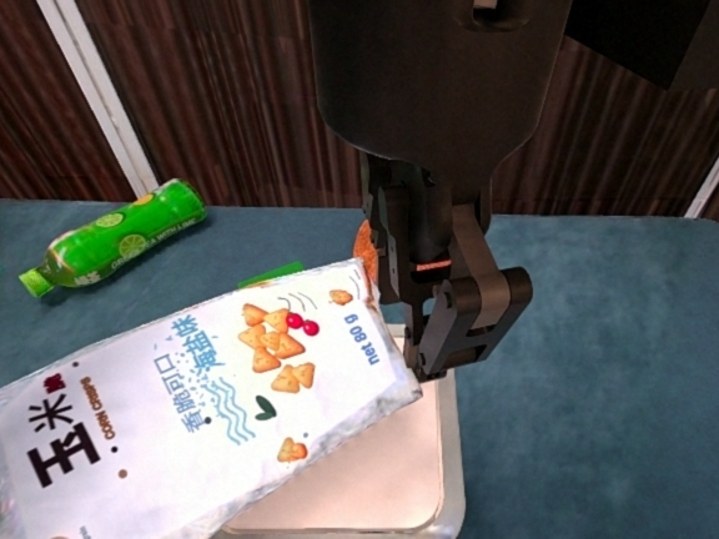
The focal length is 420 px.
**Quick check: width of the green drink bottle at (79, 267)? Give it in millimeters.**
65

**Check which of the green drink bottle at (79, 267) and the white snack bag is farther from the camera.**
green drink bottle

